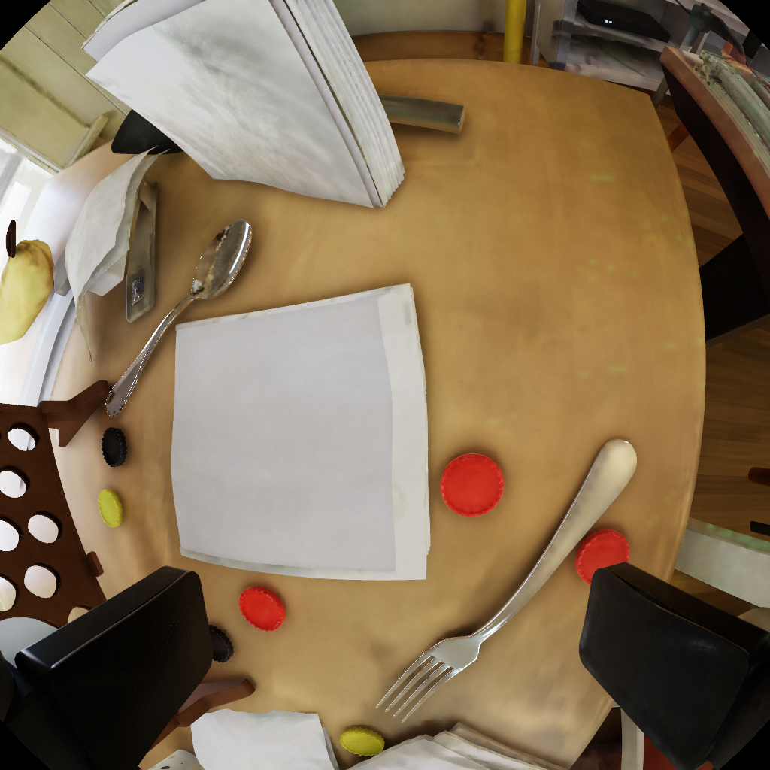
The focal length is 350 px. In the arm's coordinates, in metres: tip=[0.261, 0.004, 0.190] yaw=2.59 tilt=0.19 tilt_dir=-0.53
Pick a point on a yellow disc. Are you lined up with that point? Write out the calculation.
Yellow disc: pixel (355, 737)
Where the gripper would land: (434, 495)
Offset right in the image ≈ -0.047 m
Offset up in the image ≈ -0.190 m
Image right, in the arm's axes = (cos(yaw), sin(yaw)) = (cos(2.59), sin(2.59)) = (-0.852, 0.524)
Image up, in the arm's axes = (-sin(yaw), cos(yaw)) = (-0.524, -0.852)
Move = offset right * image right + offset up * image up = -0.047 * (-0.852, 0.524) + (-0.190) * (-0.524, -0.852) = (0.140, 0.137) m
Target = tip + move = (0.261, 0.004) + (0.140, 0.137) = (0.401, 0.141) m
Length of the move = sqrt(0.140^2 + 0.137^2) = 0.196 m
Lined up (within 0.02 m)? 0.196 >= 0.02, so no
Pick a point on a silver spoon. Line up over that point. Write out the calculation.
Silver spoon: pixel (230, 258)
Where the gripper would land: (434, 495)
Offset right in the image ≈ -0.130 m
Offset up in the image ≈ 0.146 m
Image right, in the arm's axes = (cos(yaw), sin(yaw)) = (cos(2.59), sin(2.59)) = (-0.852, 0.524)
Image up, in the arm's axes = (-sin(yaw), cos(yaw)) = (-0.524, -0.852)
Move = offset right * image right + offset up * image up = -0.130 * (-0.852, 0.524) + 0.146 * (-0.524, -0.852) = (0.034, -0.193) m
Target = tip + move = (0.261, 0.004) + (0.034, -0.193) = (0.295, -0.189) m
Length of the move = sqrt(0.034^2 + (-0.193)^2) = 0.196 m
Lined up before the move (within 0.02 m)? 0.196 >= 0.02, so no
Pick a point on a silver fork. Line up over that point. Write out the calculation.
Silver fork: pixel (575, 524)
Where the gripper would land: (434, 495)
Offset right in the image ≈ 0.074 m
Offset up in the image ≈ -0.018 m
Image right, in the arm's axes = (cos(yaw), sin(yaw)) = (cos(2.59), sin(2.59)) = (-0.852, 0.524)
Image up, in the arm's axes = (-sin(yaw), cos(yaw)) = (-0.524, -0.852)
Move = offset right * image right + offset up * image up = 0.074 * (-0.852, 0.524) + (-0.018) * (-0.524, -0.852) = (-0.054, 0.054) m
Target = tip + move = (0.261, 0.004) + (-0.054, 0.054) = (0.207, 0.058) m
Length of the move = sqrt((-0.054)^2 + 0.054^2) = 0.076 m
Lined up before the move (within 0.02 m)? 0.076 >= 0.02, so no
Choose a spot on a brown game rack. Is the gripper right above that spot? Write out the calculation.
Brown game rack: pixel (43, 495)
Where the gripper would land: (434, 495)
Offset right in the image ≈ -0.259 m
Offset up in the image ≈ -0.022 m
Image right, in the arm's axes = (cos(yaw), sin(yaw)) = (cos(2.59), sin(2.59)) = (-0.852, 0.524)
Image up, in the arm's axes = (-sin(yaw), cos(yaw)) = (-0.524, -0.852)
Move = offset right * image right + offset up * image up = -0.259 * (-0.852, 0.524) + (-0.022) * (-0.524, -0.852) = (0.232, -0.117) m
Target = tip + move = (0.261, 0.004) + (0.232, -0.117) = (0.493, -0.113) m
Length of the move = sqrt(0.232^2 + (-0.117)^2) = 0.260 m
Lined up (within 0.02 m)? 0.260 >= 0.02, so no
